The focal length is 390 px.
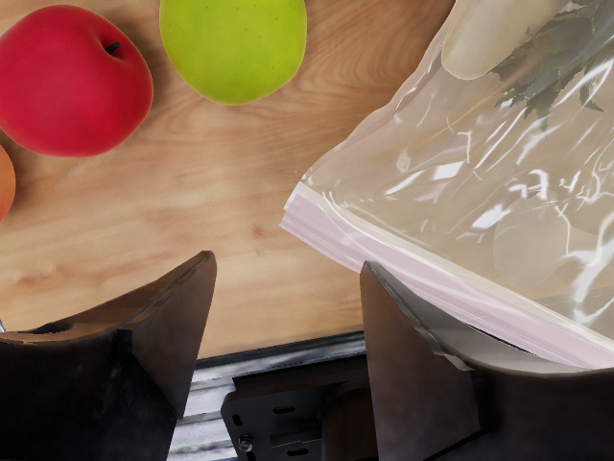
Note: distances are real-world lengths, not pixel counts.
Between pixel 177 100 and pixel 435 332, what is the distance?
0.681 feet

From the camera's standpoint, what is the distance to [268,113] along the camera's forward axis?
234 mm

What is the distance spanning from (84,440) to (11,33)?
0.612ft

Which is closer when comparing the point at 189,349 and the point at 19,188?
the point at 189,349

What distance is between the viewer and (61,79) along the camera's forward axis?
0.17m

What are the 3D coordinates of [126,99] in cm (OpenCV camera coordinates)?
(-8.7, -6.3, 18.8)

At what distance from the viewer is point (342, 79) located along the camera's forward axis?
0.742 ft

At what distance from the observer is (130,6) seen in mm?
218

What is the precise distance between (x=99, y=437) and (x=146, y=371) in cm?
1.6

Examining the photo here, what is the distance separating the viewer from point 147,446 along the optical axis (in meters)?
0.10

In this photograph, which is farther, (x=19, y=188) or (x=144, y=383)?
(x=19, y=188)

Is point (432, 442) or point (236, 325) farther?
point (236, 325)

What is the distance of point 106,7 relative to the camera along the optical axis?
218 millimetres

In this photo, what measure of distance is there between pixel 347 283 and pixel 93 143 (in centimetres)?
17.3

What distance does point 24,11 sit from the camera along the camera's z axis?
22.0 cm

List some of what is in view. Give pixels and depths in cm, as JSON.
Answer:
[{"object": "red fruit", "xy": [61, 98], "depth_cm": 17.3}]

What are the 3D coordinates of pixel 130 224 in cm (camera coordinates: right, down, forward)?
(-11.8, -0.4, 25.9)

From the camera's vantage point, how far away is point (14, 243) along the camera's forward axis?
0.27m
